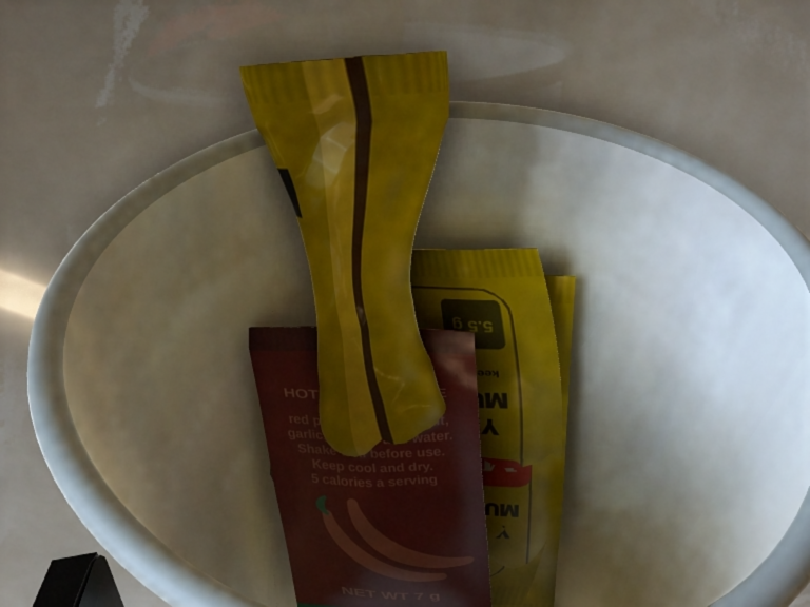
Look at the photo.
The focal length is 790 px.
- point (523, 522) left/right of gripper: Right.
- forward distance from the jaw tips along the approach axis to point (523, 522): 0.5 inches.
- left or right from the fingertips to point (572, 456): Right.
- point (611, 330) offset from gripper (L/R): Right 1.3 inches.
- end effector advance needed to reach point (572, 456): 0.7 inches.
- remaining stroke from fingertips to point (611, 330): 0.7 inches.
